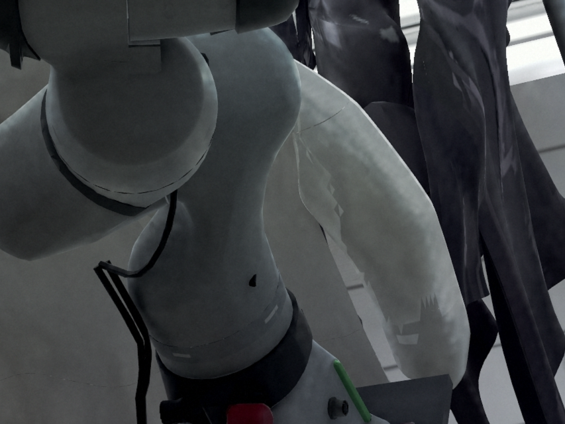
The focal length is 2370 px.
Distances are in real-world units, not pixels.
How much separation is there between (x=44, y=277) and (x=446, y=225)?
0.385 metres

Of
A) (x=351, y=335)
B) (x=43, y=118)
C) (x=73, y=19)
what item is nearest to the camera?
(x=73, y=19)

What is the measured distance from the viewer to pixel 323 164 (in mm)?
2068

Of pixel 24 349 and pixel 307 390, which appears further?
pixel 24 349

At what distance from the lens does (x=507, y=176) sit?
2.476 m

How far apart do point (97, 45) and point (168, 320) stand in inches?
15.82

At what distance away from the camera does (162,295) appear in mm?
1749

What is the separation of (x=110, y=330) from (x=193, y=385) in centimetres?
44.8

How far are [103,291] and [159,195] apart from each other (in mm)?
643

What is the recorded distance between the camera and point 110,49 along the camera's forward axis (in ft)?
4.612

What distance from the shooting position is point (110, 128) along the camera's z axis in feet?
4.653

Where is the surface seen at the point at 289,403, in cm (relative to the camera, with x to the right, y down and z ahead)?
(0.5, 14.5, 180.1)

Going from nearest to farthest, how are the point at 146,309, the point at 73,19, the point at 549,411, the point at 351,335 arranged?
the point at 73,19
the point at 146,309
the point at 351,335
the point at 549,411

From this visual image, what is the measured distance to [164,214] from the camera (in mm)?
1780

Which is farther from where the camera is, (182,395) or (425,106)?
(425,106)

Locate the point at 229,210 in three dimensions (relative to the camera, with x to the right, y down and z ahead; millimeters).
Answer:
(-38, -1, 1711)

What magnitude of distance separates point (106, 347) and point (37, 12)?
0.903 metres

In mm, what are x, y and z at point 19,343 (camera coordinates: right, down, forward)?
(-254, 127, 2299)

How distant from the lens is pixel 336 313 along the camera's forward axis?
219.4 centimetres

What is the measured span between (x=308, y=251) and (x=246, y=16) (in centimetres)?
79.0

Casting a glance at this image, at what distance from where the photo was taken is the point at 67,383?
2.301 metres

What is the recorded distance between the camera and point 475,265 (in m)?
2.343

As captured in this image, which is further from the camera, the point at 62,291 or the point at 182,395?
the point at 62,291
